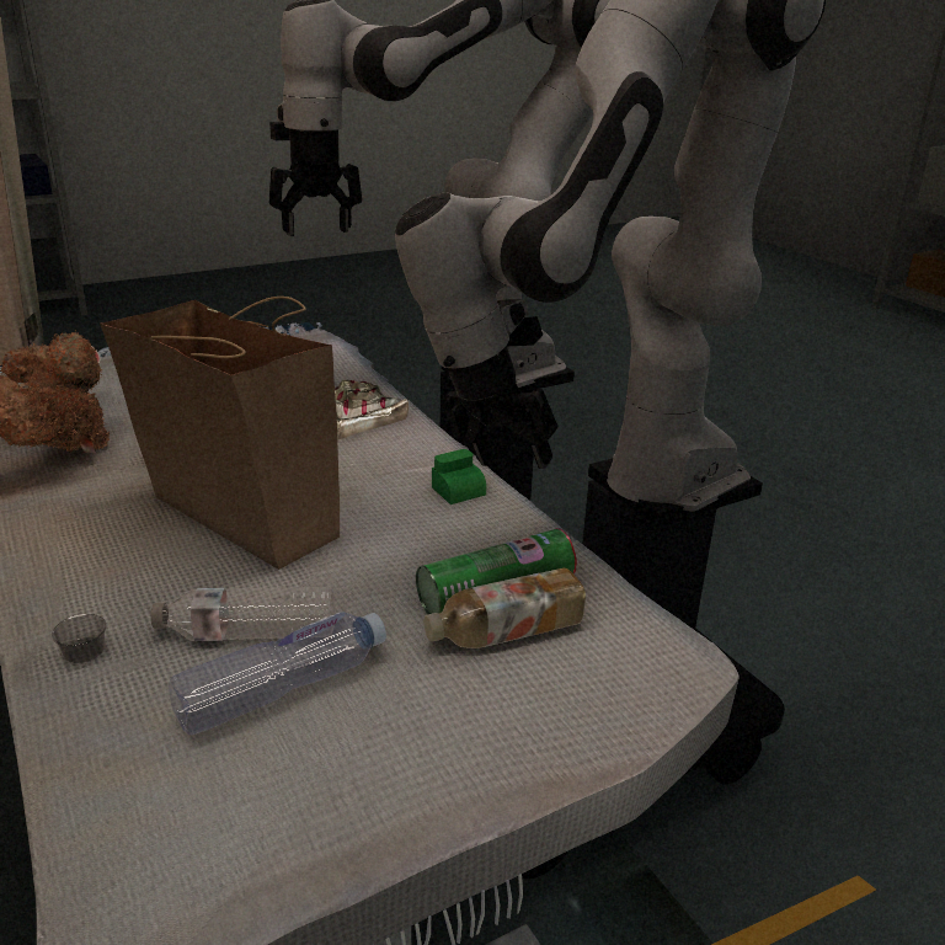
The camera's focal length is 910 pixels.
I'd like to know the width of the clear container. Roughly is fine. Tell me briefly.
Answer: Approximately 2 inches.
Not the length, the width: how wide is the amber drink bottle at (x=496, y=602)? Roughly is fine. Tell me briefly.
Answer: About 3 inches.
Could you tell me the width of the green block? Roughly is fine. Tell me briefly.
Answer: roughly 3 inches
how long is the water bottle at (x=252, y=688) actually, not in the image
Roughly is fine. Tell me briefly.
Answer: I'd put the water bottle at (x=252, y=688) at 9 inches.
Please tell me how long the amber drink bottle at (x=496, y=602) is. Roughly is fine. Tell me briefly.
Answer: I'd guess 7 inches.
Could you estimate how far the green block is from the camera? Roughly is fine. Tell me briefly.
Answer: It's 54 inches away.
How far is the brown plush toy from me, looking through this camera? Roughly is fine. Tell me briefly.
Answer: 54 inches, roughly.
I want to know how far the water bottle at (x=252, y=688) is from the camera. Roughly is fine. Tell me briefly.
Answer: About 37 inches from the camera.
